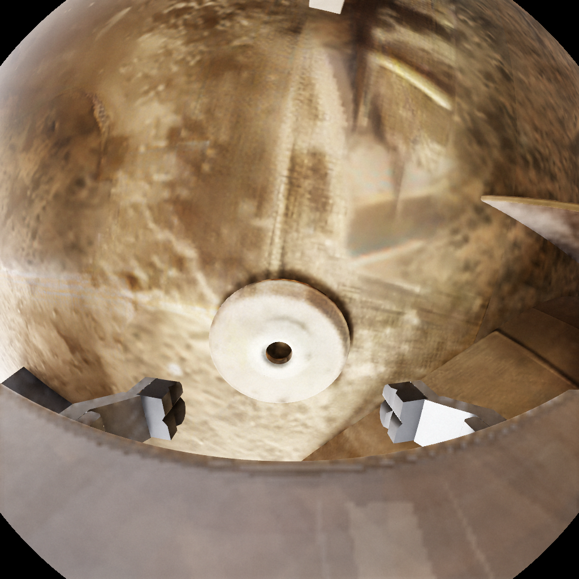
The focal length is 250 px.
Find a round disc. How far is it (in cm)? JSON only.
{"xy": [309, 375], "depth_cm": 12.6}
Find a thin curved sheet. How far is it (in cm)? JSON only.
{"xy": [562, 219], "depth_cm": 6.0}
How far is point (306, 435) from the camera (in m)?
0.14
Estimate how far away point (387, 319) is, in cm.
12.1
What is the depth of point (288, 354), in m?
0.12
